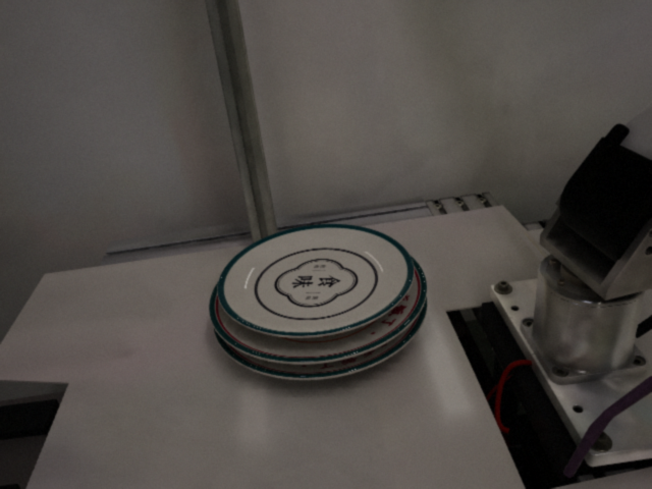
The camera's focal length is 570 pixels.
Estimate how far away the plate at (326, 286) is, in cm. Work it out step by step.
Actual span ~ 18.2 cm
Edge pixels: (218, 297), (413, 264)
Apparent span = sqrt((413 - 218)**2 + (297 - 264)**2) = 198 px
Distance = focal length * actual span / apparent span = 570 * 18.2 / 198 = 52.4 cm
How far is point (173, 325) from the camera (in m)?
0.591
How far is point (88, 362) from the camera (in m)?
0.554
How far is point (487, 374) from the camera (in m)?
0.553
